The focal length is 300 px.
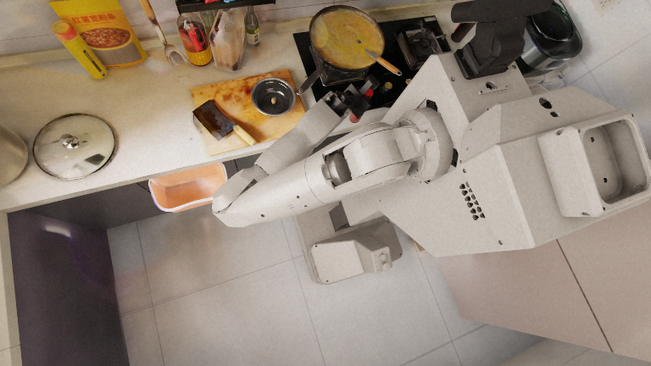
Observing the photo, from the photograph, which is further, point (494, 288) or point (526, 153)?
point (494, 288)

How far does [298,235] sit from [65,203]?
1082 mm

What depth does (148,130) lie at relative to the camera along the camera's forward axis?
3.760 feet

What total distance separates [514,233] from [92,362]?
166.4cm

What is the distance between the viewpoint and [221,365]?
1.64 metres

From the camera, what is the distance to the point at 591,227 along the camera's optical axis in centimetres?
103.6

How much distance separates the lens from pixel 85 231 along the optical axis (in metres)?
1.50

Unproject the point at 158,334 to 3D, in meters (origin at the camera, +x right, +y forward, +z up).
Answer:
(-0.898, 1.624, -0.816)

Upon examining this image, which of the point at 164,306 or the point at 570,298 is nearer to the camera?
the point at 570,298

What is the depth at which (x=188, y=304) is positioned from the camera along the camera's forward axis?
1689 mm

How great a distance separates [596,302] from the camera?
108.8cm

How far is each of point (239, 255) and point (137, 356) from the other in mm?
704

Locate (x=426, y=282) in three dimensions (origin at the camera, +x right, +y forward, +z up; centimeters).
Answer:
(66.6, 198.1, -65.5)

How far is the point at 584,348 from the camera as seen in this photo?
1778mm

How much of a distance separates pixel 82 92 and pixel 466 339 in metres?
2.40

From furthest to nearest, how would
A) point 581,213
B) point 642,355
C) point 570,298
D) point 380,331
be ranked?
point 380,331 > point 570,298 > point 642,355 > point 581,213

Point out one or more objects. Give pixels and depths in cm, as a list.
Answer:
- bottle (198, 37): 111.6 cm
- glass pan lid (86, 151): 105.7 cm
- cleaver (219, 124): 118.2 cm
- steel bowl (260, 100): 124.8 cm
- translucent plastic jug (223, 43): 112.4 cm
- gas stove (414, 55): 141.0 cm

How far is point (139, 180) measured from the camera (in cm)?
111.4
